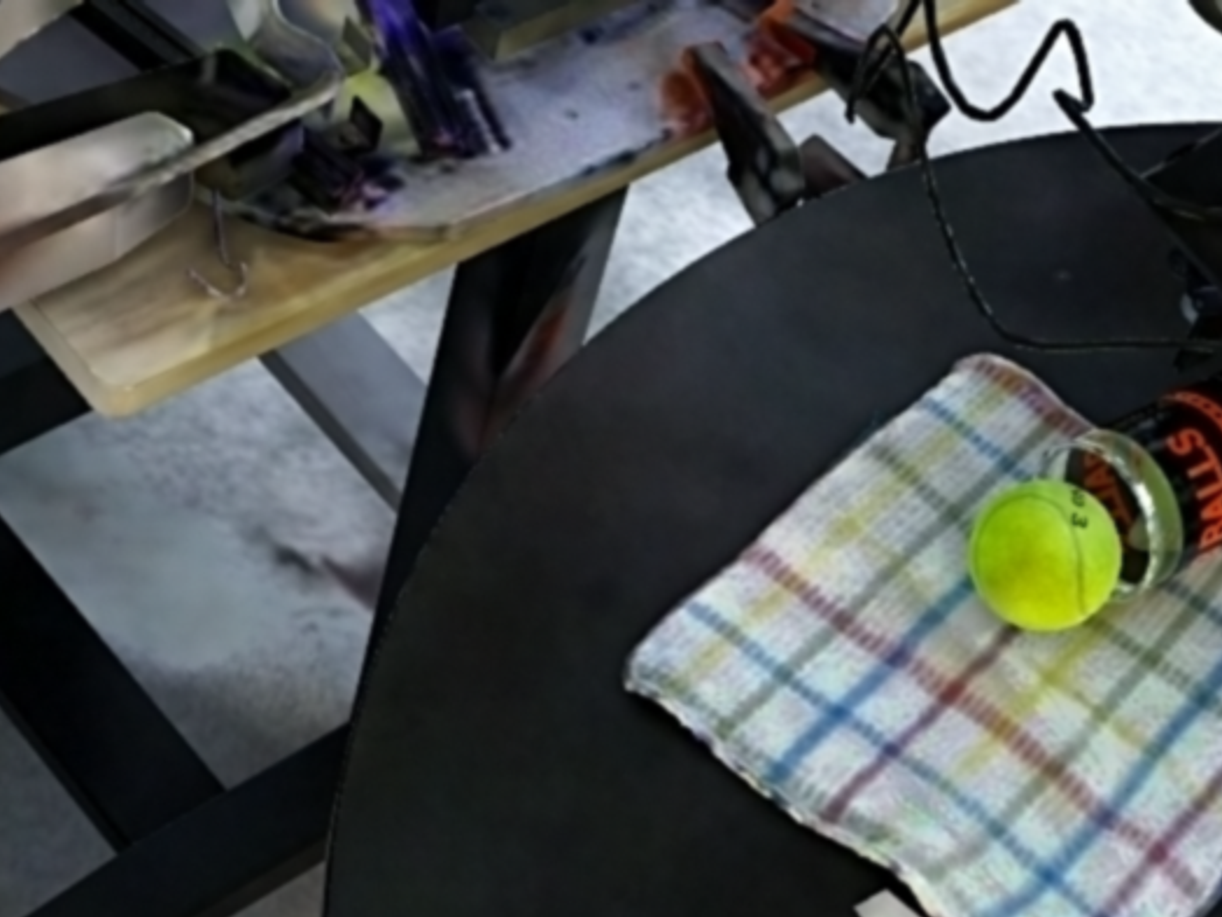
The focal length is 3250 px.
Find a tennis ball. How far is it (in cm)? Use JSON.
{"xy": [1031, 542], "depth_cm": 141.0}
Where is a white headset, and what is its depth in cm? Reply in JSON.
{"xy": [229, 120], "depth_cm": 152.8}
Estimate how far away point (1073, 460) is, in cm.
148.2
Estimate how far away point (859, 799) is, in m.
1.385
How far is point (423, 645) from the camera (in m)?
1.400
